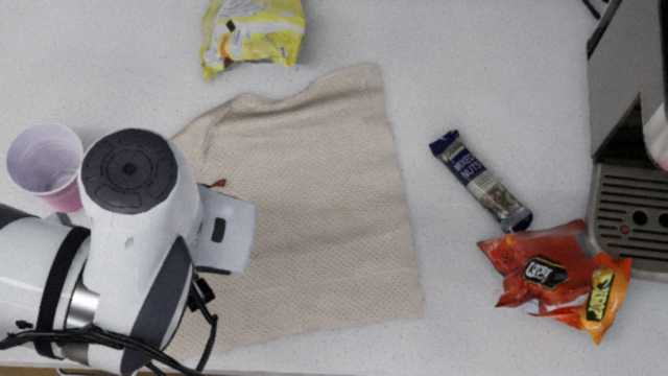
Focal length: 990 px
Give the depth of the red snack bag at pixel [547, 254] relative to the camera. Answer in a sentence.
The red snack bag at pixel [547, 254] sits about 1.15 meters away.

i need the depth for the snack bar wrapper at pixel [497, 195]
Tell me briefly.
1.24 meters from the camera.

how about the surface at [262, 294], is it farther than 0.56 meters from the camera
yes

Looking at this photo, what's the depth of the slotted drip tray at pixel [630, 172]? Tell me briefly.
Maybe 1.23 meters.

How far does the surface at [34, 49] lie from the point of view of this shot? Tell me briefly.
Looks like 1.34 meters.

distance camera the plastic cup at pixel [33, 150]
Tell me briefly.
1.20 meters.

